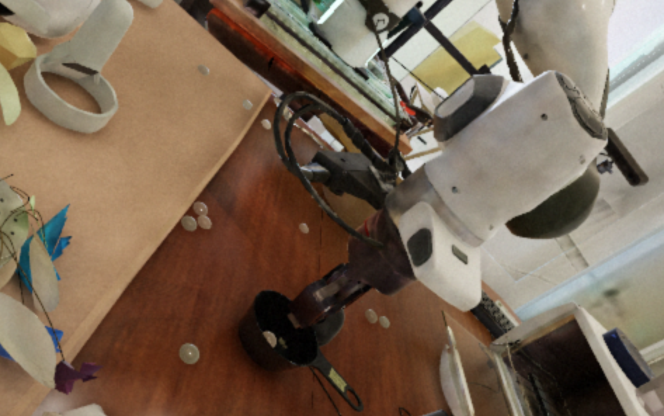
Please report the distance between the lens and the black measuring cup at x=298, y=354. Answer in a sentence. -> From the viewpoint of this photo, the black measuring cup at x=298, y=354 is 567 mm away.
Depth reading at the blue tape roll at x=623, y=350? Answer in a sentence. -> In this image, the depth of the blue tape roll at x=623, y=350 is roughly 842 mm.
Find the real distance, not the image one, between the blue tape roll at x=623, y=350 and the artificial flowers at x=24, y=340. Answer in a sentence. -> The Euclidean distance from the blue tape roll at x=623, y=350 to the artificial flowers at x=24, y=340 measures 875 mm.
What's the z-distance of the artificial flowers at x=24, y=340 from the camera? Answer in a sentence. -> The artificial flowers at x=24, y=340 appears at a camera distance of 255 mm.
